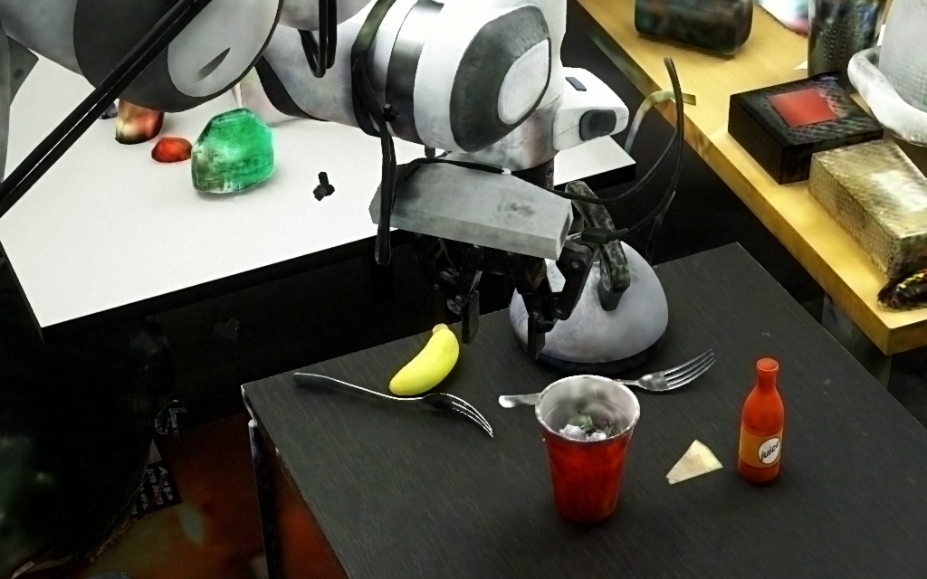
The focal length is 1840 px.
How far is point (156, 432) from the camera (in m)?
2.719
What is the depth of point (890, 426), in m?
1.543
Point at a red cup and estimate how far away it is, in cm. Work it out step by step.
Location: (573, 464)
Endpoints: (560, 512), (596, 375)
Apparent size = sqrt((596 - 560)^2 + (512 - 375)^2) = 142 px
Physical size: about 11.3 cm
Depth = focal length * physical size / apparent size = 1840 * 11.3 / 142 = 146.4 cm
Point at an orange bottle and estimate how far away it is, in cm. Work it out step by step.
Location: (762, 460)
Endpoints: (740, 432), (782, 436)
Apparent size = sqrt((782 - 740)^2 + (436 - 432)^2) = 42 px
Physical size: about 3.3 cm
Depth = focal length * physical size / apparent size = 1840 * 3.3 / 42 = 144.6 cm
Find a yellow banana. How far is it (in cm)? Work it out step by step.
Location: (426, 377)
Endpoints: (416, 356), (444, 378)
Apparent size = sqrt((444 - 416)^2 + (378 - 356)^2) = 36 px
Physical size: about 3.1 cm
Depth = focal length * physical size / apparent size = 1840 * 3.1 / 36 = 158.4 cm
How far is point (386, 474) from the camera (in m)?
1.512
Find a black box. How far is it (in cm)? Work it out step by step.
Location: (767, 120)
Endpoints: (746, 150), (847, 93)
Apparent size = sqrt((847 - 746)^2 + (150 - 93)^2) = 116 px
Physical size: about 11.8 cm
Depth = focal length * physical size / apparent size = 1840 * 11.8 / 116 = 187.2 cm
